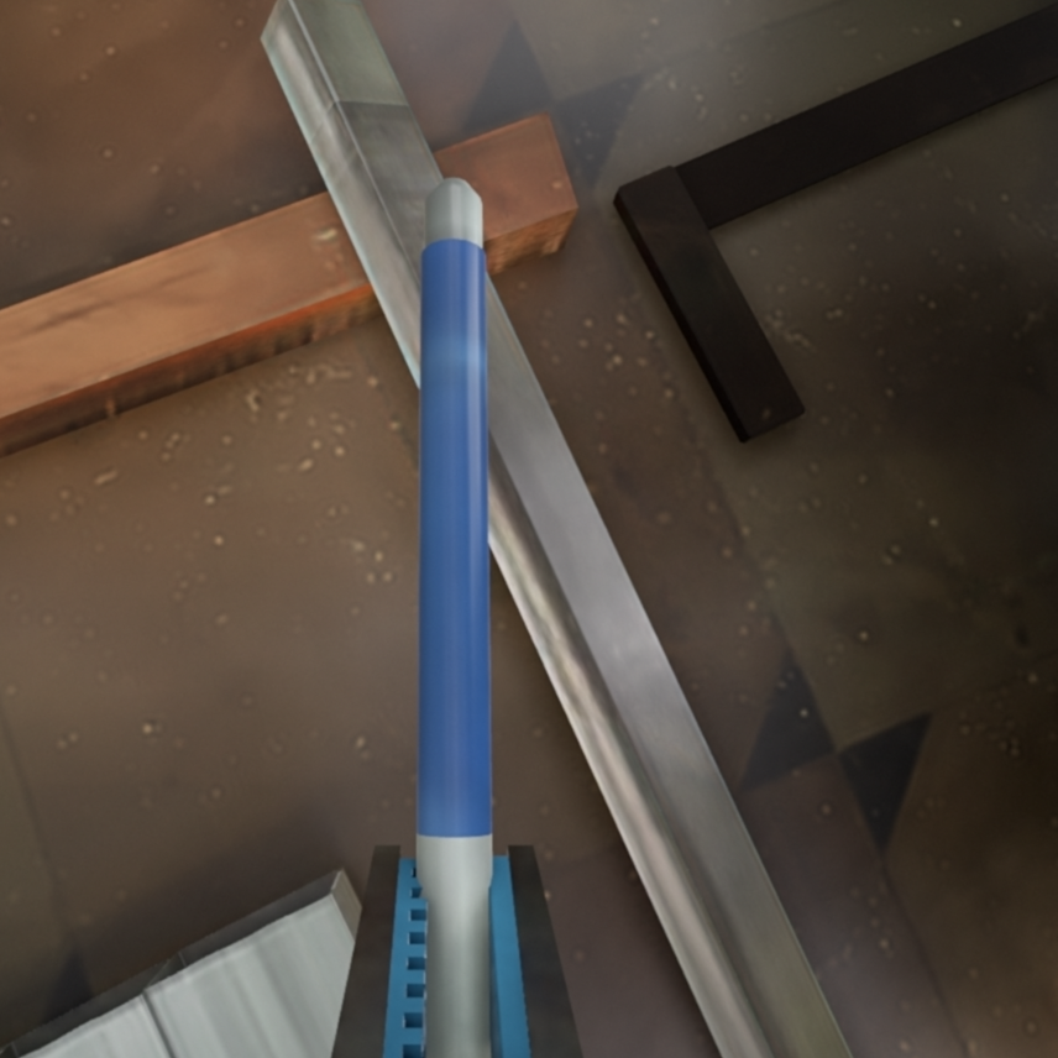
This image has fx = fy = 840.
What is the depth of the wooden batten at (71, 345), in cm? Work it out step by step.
True size ~ 5.2 cm
Endpoints: (52, 291), (99, 421)
Size in pixels = sqrt((99 - 52)**2 + (421 - 291)**2) = 138 px
Distance = focal length * true size / size in pixels = 840 * 5.2 / 138 = 31.7 cm
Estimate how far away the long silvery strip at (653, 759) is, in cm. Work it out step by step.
True size ~ 4.3 cm
Endpoints: (599, 784), (703, 736)
Size in pixels = sqrt((703 - 599)**2 + (784 - 736)**2) = 115 px
Distance = focal length * true size / size in pixels = 840 * 4.3 / 115 = 31.4 cm
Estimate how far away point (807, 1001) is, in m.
0.299
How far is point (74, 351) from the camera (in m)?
0.318
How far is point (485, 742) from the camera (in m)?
0.112
